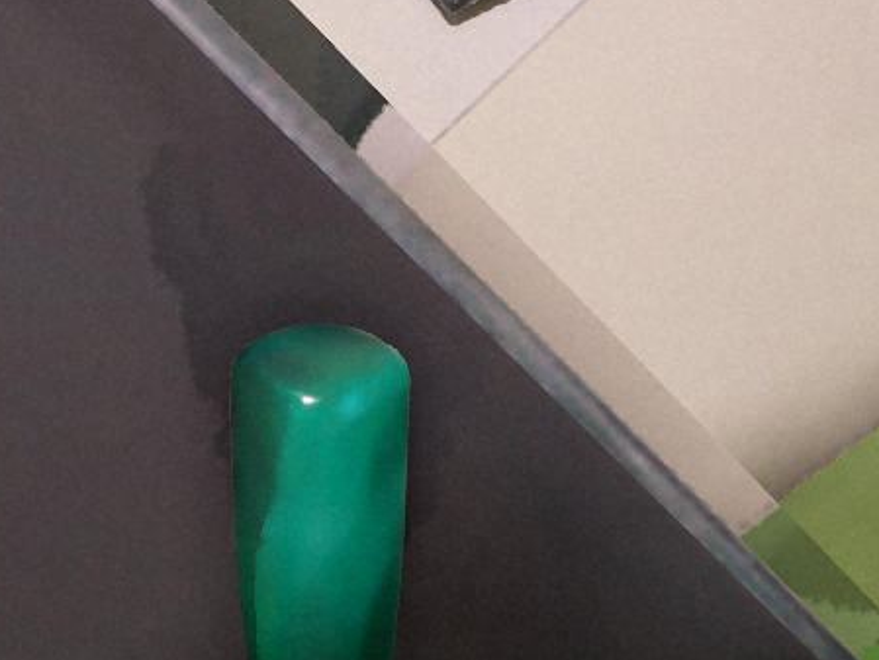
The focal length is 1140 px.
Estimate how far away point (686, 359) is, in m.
1.083
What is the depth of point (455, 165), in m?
1.007
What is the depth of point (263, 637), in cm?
14.5
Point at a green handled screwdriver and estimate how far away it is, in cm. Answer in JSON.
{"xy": [323, 566], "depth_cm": 13.8}
